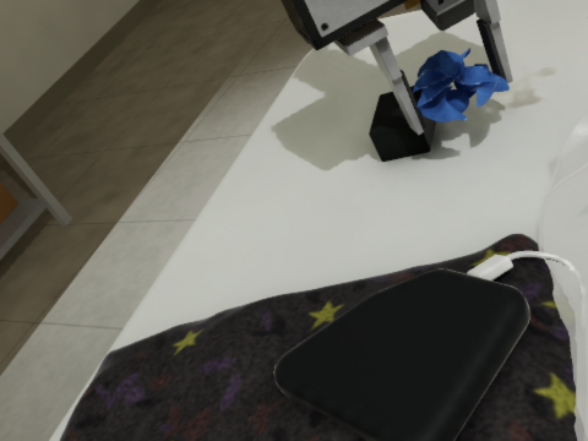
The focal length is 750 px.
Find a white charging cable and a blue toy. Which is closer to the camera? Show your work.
White charging cable: pixel (489, 270), depth ≈ 36.7 cm
Blue toy: pixel (440, 108), depth ≈ 48.3 cm
Depths: 36.7 < 48.3
Closer to the camera: white charging cable
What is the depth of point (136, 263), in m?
2.10
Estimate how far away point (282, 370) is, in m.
0.36
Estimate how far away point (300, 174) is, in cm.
57.3
